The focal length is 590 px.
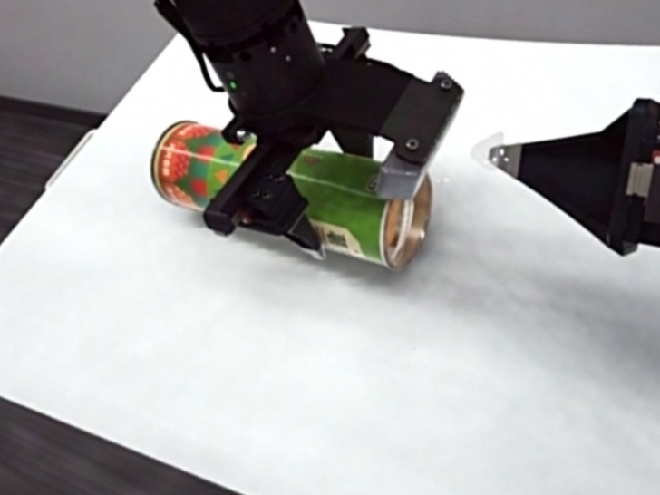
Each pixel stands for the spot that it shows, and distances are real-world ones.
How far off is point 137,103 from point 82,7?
2.824 feet

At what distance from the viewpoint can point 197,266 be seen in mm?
461

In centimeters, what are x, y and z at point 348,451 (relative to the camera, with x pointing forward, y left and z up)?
(35.4, -1.1, -11.8)

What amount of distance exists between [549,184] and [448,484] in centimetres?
17.7

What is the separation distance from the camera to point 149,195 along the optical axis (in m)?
0.519

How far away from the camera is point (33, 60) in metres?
1.561

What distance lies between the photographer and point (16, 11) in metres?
1.410

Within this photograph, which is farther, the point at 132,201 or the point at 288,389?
the point at 132,201

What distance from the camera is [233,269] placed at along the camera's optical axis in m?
0.451

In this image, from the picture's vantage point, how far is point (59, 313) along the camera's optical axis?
1.529 ft

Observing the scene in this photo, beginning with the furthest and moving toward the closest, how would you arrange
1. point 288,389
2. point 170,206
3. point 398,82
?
point 170,206 → point 288,389 → point 398,82

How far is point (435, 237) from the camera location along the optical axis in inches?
16.74

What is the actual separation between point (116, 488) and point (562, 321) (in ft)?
3.133

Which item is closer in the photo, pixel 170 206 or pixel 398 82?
pixel 398 82

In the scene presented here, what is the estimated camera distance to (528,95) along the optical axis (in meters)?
0.484

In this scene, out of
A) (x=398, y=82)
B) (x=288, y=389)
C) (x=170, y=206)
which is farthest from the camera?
(x=170, y=206)

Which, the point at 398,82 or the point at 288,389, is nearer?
the point at 398,82

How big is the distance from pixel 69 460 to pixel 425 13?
1009 mm

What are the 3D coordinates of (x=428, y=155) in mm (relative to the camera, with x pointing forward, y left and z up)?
(289, -49, 46)

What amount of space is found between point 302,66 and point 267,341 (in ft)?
0.624

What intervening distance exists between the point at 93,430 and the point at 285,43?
0.279 meters

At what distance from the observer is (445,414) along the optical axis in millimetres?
352

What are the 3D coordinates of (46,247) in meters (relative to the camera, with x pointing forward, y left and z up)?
(0.511, 0.238, 0.001)
